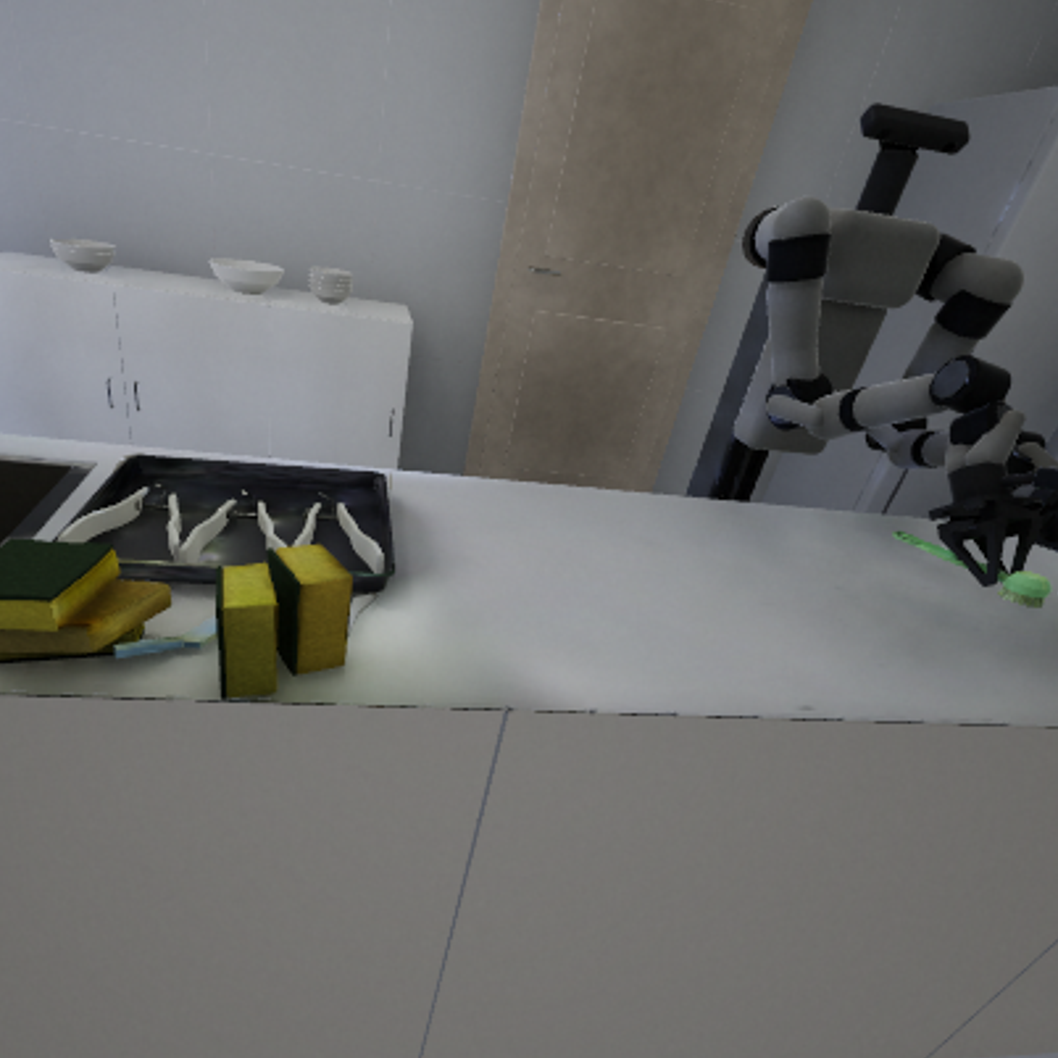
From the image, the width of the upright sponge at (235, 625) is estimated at 4.5 centimeters.
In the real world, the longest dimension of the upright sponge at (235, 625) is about 11.2 centimeters.
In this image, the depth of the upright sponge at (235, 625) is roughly 51.0 centimeters.
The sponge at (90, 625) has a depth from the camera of 53.2 centimeters.
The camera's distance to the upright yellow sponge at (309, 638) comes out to 56.7 centimeters.
